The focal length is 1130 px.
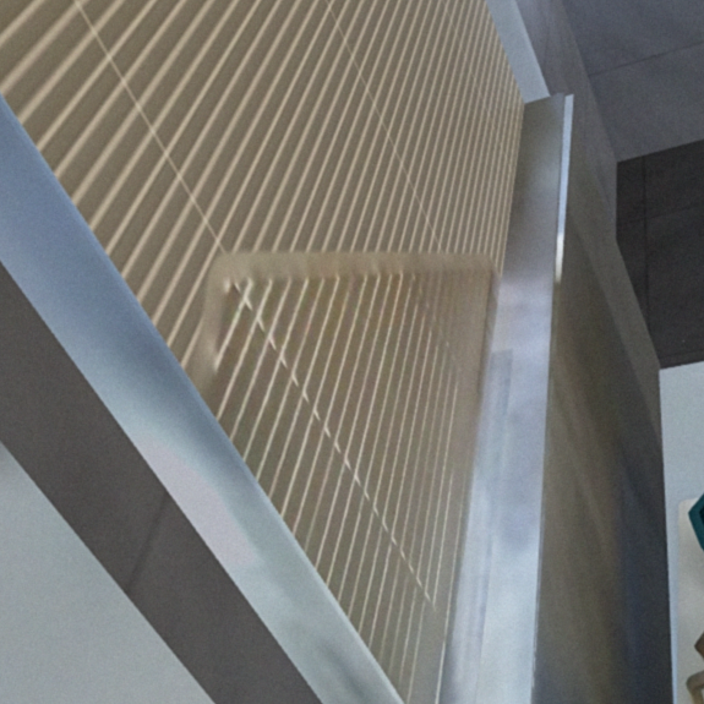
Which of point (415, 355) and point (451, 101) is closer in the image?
point (415, 355)

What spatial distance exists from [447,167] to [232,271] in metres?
0.597

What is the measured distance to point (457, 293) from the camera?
1283 millimetres

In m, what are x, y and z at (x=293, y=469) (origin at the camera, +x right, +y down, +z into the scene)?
(-0.043, 0.086, 0.835)

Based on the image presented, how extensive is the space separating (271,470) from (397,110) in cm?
55.1

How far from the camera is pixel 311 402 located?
2.905ft

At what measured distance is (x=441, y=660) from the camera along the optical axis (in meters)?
1.018

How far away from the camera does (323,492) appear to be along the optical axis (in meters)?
0.873

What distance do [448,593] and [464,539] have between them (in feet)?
0.272

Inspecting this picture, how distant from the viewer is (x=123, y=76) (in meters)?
0.731

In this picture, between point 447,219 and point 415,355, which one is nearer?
point 415,355

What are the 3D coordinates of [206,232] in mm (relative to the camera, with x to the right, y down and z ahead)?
(-101, -83, 789)

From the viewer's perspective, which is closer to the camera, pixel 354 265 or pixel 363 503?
pixel 363 503

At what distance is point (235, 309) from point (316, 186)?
21.4 cm

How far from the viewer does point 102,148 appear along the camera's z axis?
27.30 inches

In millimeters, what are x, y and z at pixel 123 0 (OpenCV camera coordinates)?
(-152, -233, 750)

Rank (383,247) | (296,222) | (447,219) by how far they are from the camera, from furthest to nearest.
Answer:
1. (447,219)
2. (383,247)
3. (296,222)

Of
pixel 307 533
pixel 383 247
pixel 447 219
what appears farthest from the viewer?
pixel 447 219

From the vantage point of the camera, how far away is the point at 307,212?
3.124 feet

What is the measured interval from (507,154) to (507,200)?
93mm

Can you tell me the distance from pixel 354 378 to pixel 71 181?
1.222 ft

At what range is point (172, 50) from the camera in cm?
79.7

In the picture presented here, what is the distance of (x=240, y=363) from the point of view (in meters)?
0.796
